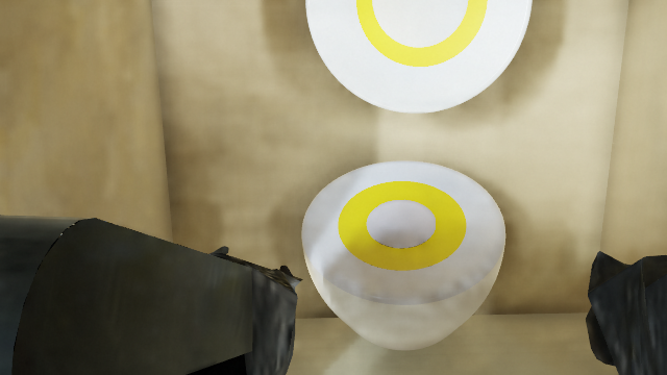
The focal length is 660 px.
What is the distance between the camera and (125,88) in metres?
0.117

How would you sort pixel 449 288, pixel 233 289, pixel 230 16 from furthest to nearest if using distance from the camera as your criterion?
pixel 230 16 → pixel 449 288 → pixel 233 289

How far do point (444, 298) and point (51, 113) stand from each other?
6.9 cm

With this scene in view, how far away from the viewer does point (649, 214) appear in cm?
13.0

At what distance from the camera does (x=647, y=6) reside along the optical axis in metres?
0.130

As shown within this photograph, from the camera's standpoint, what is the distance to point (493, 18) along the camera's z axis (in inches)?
4.45

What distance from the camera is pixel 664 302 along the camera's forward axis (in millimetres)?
82

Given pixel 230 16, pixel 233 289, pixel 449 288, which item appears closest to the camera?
pixel 233 289

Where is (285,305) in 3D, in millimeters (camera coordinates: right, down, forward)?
(-6, 14, 80)

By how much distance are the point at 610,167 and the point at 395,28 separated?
66 millimetres

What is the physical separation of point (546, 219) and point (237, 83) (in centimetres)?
7.6

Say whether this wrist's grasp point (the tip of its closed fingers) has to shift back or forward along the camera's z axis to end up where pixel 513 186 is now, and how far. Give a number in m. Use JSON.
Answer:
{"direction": "forward", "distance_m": 0.042}

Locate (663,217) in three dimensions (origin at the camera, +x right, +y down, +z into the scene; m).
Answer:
(0.063, 0.006, 0.125)

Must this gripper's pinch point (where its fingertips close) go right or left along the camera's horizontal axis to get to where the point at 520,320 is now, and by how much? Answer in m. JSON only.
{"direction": "right", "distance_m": 0.027}

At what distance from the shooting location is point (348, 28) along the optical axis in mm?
112

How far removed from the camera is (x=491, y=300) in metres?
0.155

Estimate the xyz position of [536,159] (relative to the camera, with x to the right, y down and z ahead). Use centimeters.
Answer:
(4.5, -0.6, 14.7)

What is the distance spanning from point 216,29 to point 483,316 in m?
0.089

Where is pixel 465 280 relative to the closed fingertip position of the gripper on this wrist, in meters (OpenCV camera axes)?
(0.007, -0.001, 0.008)

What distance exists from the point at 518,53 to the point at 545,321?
62 mm

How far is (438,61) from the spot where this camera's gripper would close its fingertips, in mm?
40

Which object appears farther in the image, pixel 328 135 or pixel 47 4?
pixel 328 135

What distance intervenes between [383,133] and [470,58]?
3.4cm

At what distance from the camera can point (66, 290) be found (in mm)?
31

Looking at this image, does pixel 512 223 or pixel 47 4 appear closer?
pixel 47 4

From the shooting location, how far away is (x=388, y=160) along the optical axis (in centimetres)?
14.6

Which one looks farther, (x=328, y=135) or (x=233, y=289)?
(x=328, y=135)
